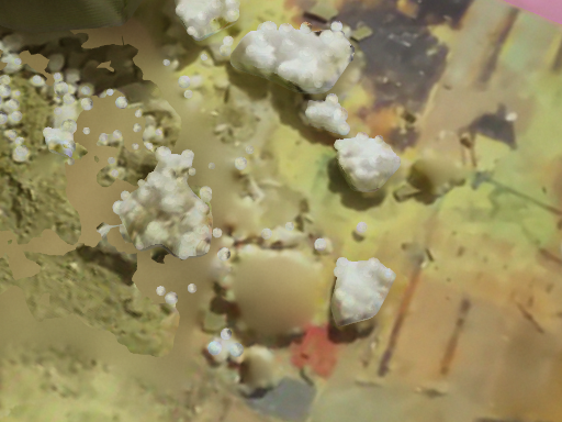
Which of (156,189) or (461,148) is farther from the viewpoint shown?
(461,148)

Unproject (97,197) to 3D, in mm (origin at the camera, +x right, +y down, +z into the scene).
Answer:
(-60, -5, 369)

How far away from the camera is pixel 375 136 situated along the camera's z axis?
376 millimetres

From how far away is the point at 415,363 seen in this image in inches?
14.31

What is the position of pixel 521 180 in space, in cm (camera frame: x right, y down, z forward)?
(8.4, -1.1, 39.3)

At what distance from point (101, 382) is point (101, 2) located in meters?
0.126

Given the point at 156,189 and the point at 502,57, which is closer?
the point at 156,189

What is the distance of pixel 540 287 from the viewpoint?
1.244 feet

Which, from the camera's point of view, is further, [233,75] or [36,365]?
[233,75]

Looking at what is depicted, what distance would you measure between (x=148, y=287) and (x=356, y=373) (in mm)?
72

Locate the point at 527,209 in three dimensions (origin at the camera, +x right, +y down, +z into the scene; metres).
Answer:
(0.085, -0.001, 0.389)

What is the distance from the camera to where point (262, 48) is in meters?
0.382

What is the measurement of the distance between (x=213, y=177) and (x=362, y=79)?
0.066m

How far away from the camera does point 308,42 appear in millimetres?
384

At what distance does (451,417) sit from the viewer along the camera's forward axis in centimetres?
35.9

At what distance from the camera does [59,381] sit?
346 mm

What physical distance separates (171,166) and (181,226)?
0.021 metres

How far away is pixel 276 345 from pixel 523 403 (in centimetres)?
8.2

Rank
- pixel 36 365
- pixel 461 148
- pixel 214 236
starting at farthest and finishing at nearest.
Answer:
pixel 461 148
pixel 214 236
pixel 36 365

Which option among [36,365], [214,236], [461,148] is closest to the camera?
[36,365]

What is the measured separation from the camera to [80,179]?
370 mm

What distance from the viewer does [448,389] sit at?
362 mm

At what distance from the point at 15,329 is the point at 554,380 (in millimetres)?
174
